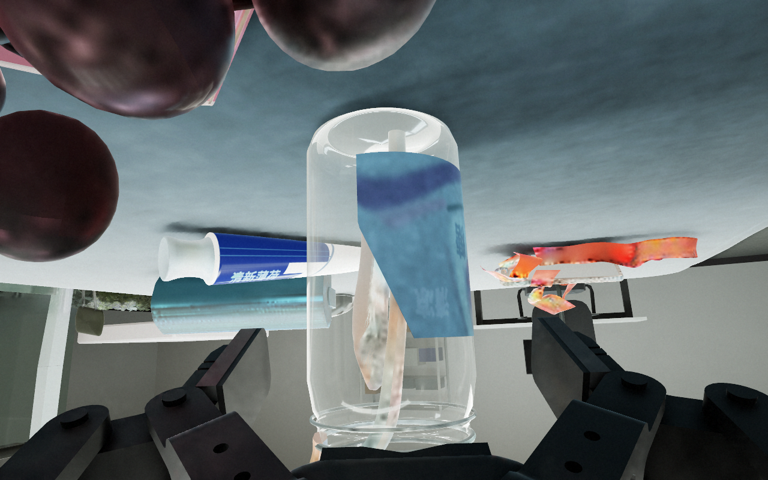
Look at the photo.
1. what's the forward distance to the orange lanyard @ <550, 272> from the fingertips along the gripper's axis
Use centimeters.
The orange lanyard @ <550, 272> is 23.4 cm ahead.
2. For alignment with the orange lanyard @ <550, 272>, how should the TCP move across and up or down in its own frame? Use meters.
It's 0.138 m to the right and 0.045 m down.
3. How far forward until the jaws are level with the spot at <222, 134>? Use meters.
0.031 m in the pointing direction.
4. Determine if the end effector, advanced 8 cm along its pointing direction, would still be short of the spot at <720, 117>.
no
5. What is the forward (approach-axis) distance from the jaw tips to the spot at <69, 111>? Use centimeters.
Roughly 1.2 cm ahead of the tips.
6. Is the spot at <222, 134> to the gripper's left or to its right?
I'm going with left.
